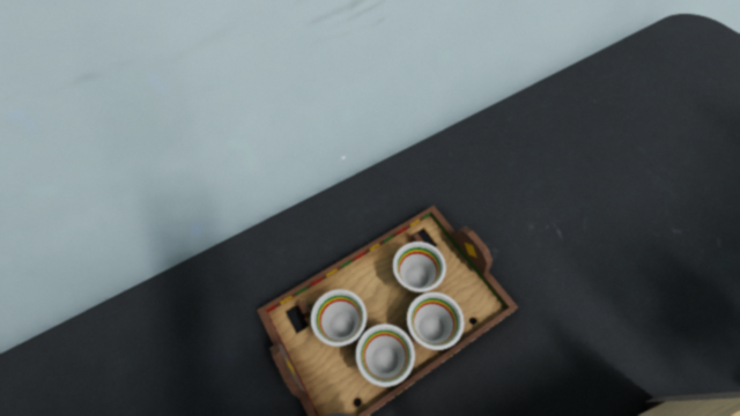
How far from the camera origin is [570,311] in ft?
0.994

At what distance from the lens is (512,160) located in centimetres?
37.5

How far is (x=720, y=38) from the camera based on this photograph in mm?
451

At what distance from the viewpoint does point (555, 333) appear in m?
0.295

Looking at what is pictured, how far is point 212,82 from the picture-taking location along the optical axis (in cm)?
23.8

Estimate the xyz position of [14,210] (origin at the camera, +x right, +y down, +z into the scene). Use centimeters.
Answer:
(-21.8, 0.2, 23.4)

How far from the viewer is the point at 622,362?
0.931 feet

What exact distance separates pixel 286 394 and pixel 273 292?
3.10 inches

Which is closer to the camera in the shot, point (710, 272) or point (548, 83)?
point (710, 272)

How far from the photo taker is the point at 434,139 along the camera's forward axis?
391 mm

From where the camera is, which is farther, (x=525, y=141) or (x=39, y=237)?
(x=525, y=141)

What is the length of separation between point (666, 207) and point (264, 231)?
14.39 inches

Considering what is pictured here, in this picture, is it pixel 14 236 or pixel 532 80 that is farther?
pixel 532 80

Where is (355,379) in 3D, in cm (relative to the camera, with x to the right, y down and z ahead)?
(-1.1, 12.6, 27.8)

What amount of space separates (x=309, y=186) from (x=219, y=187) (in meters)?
0.093

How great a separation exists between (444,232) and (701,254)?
21.6cm

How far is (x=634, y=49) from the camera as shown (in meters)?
0.447
